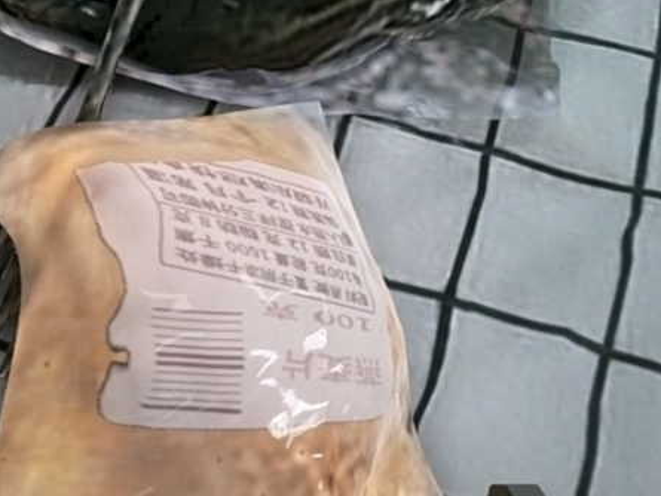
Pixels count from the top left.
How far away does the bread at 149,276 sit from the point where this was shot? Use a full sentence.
Looking through the camera, the bread at 149,276 is about 203 millimetres away.
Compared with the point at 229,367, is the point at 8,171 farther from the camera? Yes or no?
yes
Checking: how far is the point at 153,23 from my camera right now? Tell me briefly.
The point at 153,23 sits 276 millimetres from the camera.
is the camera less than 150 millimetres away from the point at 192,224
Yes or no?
no
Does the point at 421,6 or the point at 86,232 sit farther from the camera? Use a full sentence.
Of the point at 421,6 and the point at 86,232, the more remote from the camera is the point at 421,6.
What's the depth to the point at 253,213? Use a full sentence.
Relative to the camera, the point at 253,213 sits at a depth of 217 millimetres.
